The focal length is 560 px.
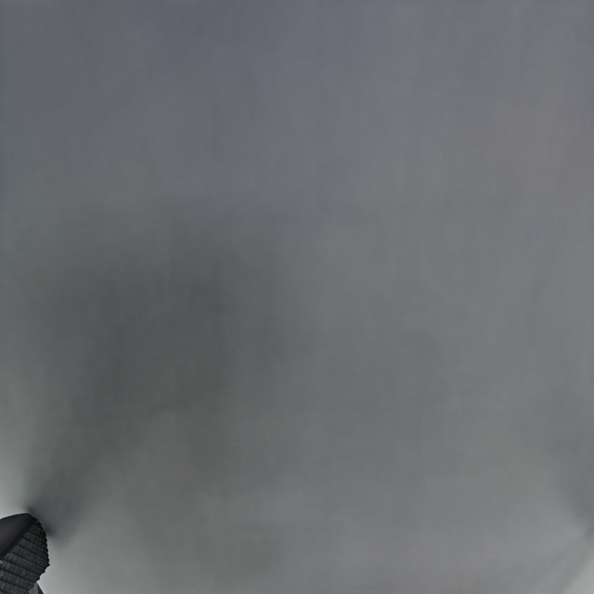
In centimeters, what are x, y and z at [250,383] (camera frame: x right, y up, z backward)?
(-0.5, -0.9, -5.6)

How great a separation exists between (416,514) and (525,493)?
1.5cm

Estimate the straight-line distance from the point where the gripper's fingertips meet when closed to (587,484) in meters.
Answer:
0.042

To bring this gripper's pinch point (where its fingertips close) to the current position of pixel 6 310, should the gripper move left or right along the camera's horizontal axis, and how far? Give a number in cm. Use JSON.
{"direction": "left", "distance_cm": 3.4}

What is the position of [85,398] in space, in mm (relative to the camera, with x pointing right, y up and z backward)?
(-23, -11, -62)

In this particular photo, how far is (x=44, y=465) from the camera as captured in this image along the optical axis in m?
0.077

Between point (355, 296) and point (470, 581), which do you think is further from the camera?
point (470, 581)

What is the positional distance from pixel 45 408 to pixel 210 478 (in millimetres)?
21

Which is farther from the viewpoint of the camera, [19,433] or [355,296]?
[19,433]

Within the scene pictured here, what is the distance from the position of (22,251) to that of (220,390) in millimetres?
23

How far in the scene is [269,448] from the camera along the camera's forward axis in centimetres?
6.2

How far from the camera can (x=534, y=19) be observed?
3.5cm

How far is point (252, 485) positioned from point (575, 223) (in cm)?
4.5

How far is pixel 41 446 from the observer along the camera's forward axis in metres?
0.074

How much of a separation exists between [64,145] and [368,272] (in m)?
0.026

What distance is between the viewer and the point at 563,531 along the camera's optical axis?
3.32 inches

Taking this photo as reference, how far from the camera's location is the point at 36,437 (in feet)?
0.238

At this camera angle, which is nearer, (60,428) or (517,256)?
(517,256)

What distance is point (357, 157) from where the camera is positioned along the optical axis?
40 mm

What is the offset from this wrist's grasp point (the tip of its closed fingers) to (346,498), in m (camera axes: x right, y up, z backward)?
(0.002, 0.016, 0.026)

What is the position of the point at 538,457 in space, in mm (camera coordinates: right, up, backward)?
(29, -19, -68)

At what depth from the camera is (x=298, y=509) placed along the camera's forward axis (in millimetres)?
69

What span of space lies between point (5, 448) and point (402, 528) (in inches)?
2.23

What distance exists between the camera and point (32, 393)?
66 millimetres
